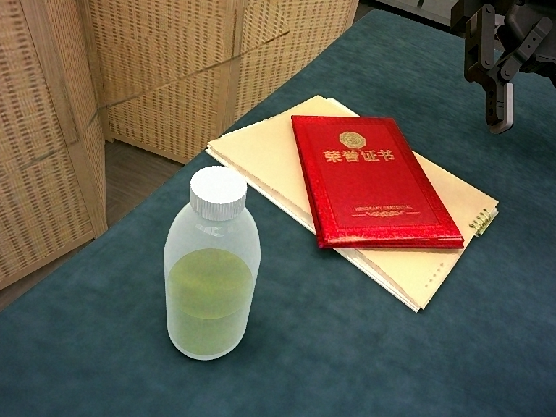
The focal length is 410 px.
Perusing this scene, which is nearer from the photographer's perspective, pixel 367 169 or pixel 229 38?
pixel 367 169

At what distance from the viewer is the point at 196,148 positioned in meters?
1.49

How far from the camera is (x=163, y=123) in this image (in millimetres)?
1467

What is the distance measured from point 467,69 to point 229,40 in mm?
973

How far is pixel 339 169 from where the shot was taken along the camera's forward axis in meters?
0.47

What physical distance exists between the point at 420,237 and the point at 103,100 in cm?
137.9

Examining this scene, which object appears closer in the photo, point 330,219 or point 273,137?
point 330,219

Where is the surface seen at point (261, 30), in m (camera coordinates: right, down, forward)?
(-0.048, -0.536, 1.230)

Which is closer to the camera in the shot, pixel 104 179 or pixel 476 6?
pixel 476 6

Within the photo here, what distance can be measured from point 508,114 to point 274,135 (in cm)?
27.8

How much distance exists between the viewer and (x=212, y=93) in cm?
132.6

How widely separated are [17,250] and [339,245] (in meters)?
0.99

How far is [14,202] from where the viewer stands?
3.227 feet

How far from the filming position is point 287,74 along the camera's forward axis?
1.41 meters

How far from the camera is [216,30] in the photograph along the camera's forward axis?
118.9cm

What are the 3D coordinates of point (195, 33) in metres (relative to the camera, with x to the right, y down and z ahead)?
(-0.240, -0.514, 1.212)

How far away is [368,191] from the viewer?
450 mm
